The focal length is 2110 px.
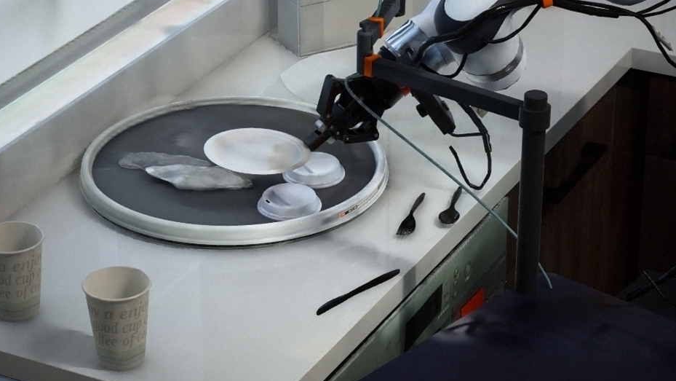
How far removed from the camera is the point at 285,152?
119.27 inches

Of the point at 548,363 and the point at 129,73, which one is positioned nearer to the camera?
the point at 548,363

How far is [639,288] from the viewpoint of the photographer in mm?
3008

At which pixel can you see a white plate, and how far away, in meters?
(239, 146), 3.037 meters

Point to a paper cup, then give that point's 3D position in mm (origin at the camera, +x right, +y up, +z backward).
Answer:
[106,299], at (-286, -134, -2606)

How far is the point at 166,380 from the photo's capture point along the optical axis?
8.693 feet

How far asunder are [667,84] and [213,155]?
962 millimetres

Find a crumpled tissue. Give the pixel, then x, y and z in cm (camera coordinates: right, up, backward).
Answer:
(194, 180), at (-20.9, 1.5, -306.4)

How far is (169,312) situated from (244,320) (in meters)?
0.105

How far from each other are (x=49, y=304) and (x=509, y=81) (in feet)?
2.354

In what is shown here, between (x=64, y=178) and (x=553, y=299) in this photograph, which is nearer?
(x=553, y=299)

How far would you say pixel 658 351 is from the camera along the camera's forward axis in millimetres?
2646

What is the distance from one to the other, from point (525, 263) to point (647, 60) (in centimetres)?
92.1

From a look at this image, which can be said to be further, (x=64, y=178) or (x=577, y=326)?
(x=64, y=178)

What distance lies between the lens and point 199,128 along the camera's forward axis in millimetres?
3252

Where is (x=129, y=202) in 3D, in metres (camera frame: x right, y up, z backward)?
(-0.300, -0.018, -3.032)

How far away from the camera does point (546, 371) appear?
260.5 cm

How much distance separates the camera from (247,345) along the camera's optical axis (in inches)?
107.20

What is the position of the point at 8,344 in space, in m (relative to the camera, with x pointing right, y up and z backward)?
(-0.427, -0.200, -2.730)

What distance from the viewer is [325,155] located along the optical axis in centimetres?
312.4
